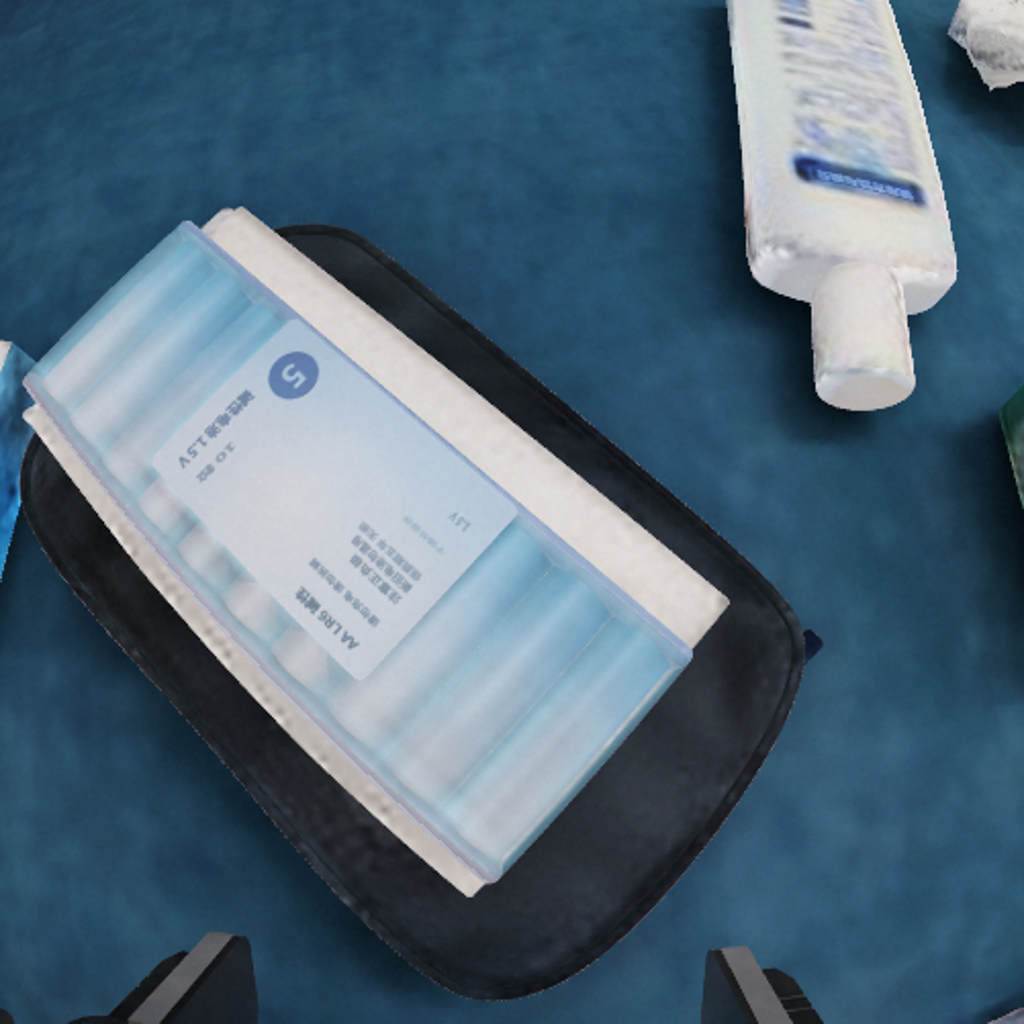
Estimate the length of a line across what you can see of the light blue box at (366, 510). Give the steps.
Real size: about 5.3 cm
Endpoints: (242, 651), (437, 432)
Size in pixels = sqrt((437 - 242)^2 + (651 - 432)^2) = 293 px
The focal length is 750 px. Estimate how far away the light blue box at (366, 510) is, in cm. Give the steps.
Depth = focal length * real size / size in pixels = 750 * 5.3 / 293 = 13.6 cm
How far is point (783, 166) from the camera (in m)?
0.216
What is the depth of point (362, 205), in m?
0.248
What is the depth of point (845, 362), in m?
0.201
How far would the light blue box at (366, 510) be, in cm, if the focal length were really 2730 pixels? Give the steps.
Depth = focal length * real size / size in pixels = 2730 * 5.3 / 293 = 49.4 cm
